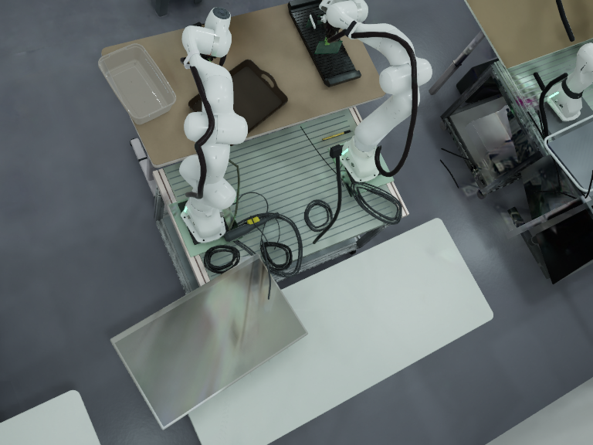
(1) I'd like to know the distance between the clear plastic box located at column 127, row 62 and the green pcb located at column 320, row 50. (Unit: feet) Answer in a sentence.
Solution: The vector from the clear plastic box located at column 127, row 62 to the green pcb located at column 320, row 50 has a length of 2.9 ft.
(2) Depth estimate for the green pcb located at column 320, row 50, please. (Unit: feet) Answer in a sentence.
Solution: The estimated depth of the green pcb located at column 320, row 50 from the camera is 9.6 ft.
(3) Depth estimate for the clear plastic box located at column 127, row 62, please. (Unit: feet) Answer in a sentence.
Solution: In camera coordinates, the clear plastic box located at column 127, row 62 has a depth of 9.1 ft.
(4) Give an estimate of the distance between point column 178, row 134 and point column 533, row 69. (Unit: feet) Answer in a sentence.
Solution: A string stretched from point column 178, row 134 to point column 533, row 69 would measure 6.9 ft.
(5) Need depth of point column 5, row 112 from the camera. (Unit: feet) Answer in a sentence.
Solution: Relative to the camera, point column 5, row 112 sits at a depth of 11.7 ft.
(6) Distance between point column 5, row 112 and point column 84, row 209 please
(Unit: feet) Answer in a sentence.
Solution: Taking depth into account, point column 5, row 112 and point column 84, row 209 are 2.4 ft apart.
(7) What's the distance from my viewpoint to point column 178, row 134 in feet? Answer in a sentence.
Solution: Point column 178, row 134 lies at roughly 9.0 ft from the camera.
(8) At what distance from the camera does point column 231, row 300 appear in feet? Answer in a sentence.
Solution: Along the camera's viewing axis, point column 231, row 300 is 8.8 ft out.
